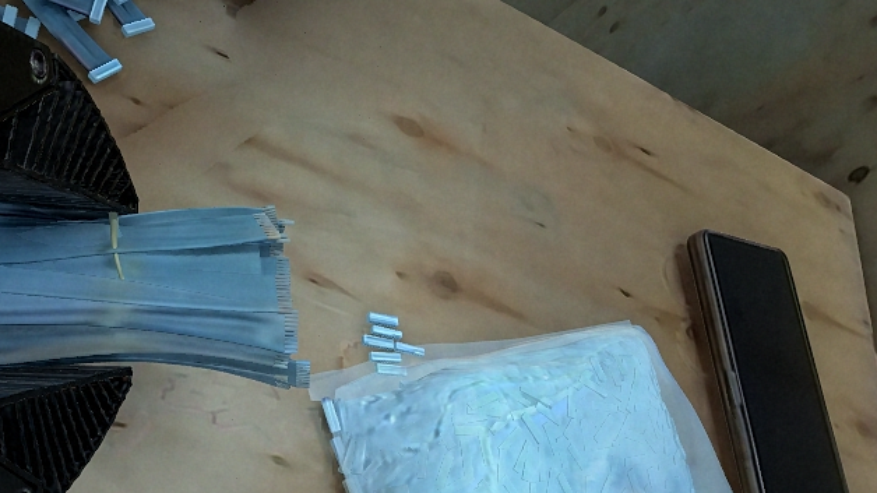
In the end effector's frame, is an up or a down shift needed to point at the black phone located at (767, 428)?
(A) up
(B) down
B
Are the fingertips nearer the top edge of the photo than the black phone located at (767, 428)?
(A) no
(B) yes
B
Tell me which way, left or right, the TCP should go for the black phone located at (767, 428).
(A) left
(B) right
B
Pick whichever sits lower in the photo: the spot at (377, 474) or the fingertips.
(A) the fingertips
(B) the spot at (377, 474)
B
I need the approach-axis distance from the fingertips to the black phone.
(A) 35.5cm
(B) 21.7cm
B
